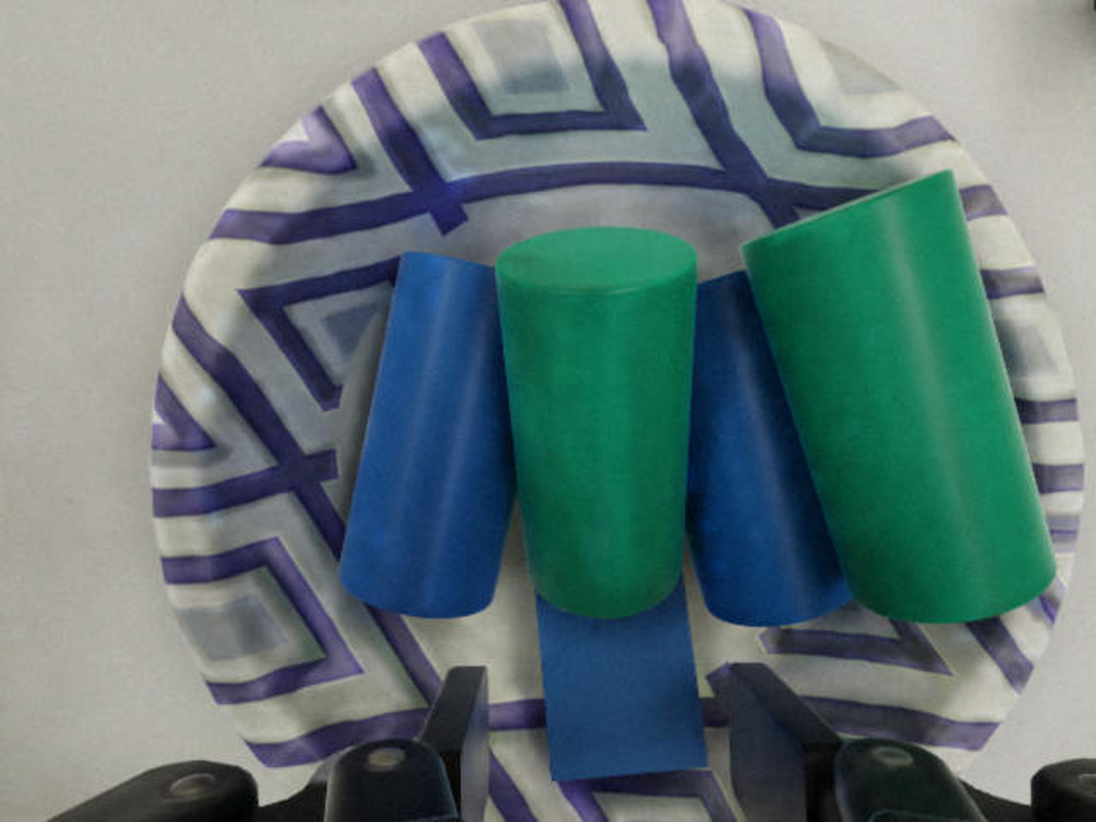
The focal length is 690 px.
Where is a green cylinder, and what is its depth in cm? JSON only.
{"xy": [608, 324], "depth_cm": 9.0}
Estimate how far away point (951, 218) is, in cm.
8.8
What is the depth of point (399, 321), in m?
0.115
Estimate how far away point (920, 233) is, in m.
0.087
